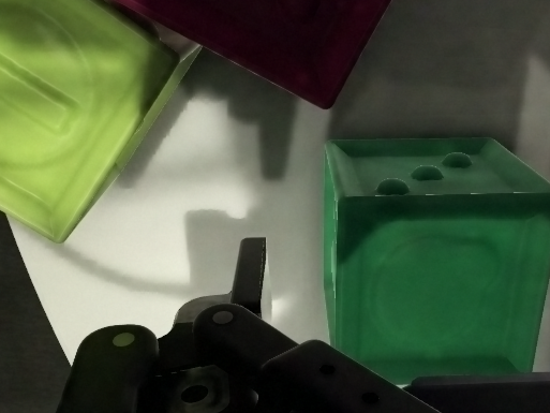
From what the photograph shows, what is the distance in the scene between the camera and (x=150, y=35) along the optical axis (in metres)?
0.12

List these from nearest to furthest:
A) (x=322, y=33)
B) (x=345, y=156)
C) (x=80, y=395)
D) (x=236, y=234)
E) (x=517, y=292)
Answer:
(x=80, y=395) < (x=322, y=33) < (x=517, y=292) < (x=345, y=156) < (x=236, y=234)

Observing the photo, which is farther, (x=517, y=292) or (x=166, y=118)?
(x=166, y=118)

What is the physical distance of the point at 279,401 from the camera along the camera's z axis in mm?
92

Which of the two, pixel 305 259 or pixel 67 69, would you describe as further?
pixel 305 259

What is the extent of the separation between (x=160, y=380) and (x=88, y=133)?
0.06 meters

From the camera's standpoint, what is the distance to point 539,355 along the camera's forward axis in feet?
0.69

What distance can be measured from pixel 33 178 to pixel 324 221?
90 millimetres

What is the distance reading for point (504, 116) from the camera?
17.7cm

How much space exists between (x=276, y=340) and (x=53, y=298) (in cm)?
12.8

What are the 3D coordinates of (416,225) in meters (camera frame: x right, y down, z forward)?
(0.034, 0.005, 0.137)

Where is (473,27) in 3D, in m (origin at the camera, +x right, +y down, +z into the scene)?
(0.058, -0.052, 0.167)

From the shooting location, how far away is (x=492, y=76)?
17.2 cm

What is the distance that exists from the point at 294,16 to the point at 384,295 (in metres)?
0.07

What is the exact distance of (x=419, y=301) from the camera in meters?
0.14

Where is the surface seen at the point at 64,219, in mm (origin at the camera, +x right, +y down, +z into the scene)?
(-48, 3, 134)

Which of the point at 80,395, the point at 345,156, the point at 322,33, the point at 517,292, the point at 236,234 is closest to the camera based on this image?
the point at 80,395

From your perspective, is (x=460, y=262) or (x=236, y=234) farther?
(x=236, y=234)

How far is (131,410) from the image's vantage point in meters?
0.09

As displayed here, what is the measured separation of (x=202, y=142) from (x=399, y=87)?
63 mm

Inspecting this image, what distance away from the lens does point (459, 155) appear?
0.17 metres

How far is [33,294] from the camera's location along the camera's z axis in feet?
3.46

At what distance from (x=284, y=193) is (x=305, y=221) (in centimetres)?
1.2
